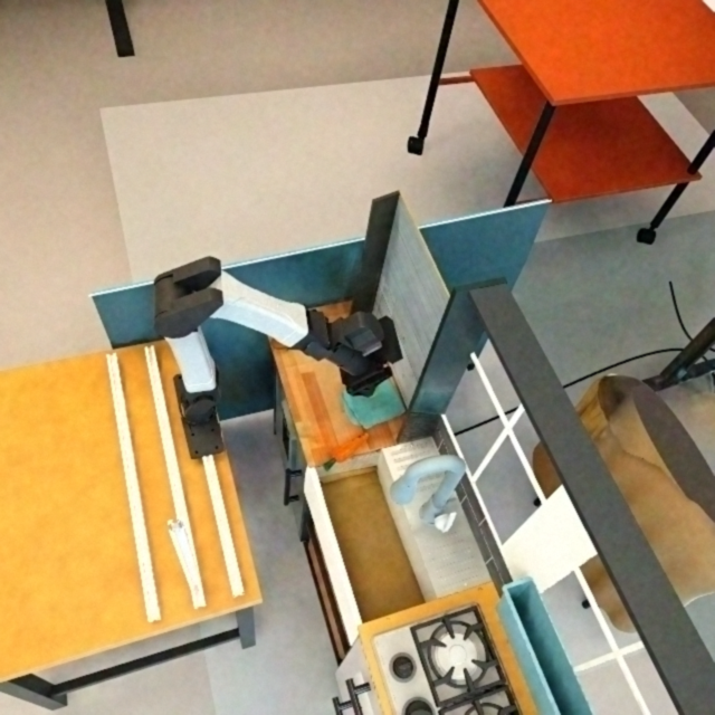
### Distance from camera: which is greater, the oven door at pixel (361,699) or the tap spout at pixel (406,494)?
the oven door

### From where the camera is, is the surface at (178,663) the more distant one compared to the orange carrot at pixel (339,453)? Write 1 for yes and 0 for no.
1

### From the camera, how far is the surface at (692,72)?
1.96m

### Work out how much farther the surface at (160,118) lies from the camera than the surface at (216,496) does.
1.37m

